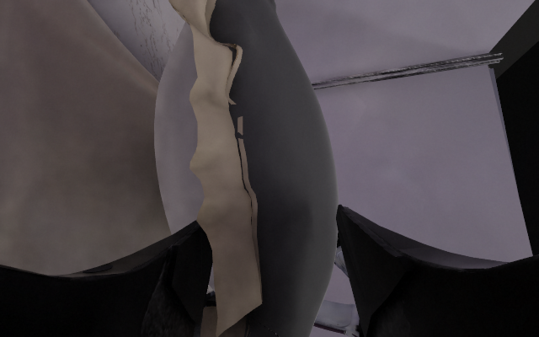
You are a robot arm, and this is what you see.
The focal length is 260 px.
The gap from the gripper tips to the spot at (168,181) is around 5.1 in.
The spot at (173,140) lies to the gripper's left.
To be level with the spot at (173,140), the gripper must still advance 3.5 in.
Distance from the claw tips to the spot at (275,71) is estimated at 3.6 in.
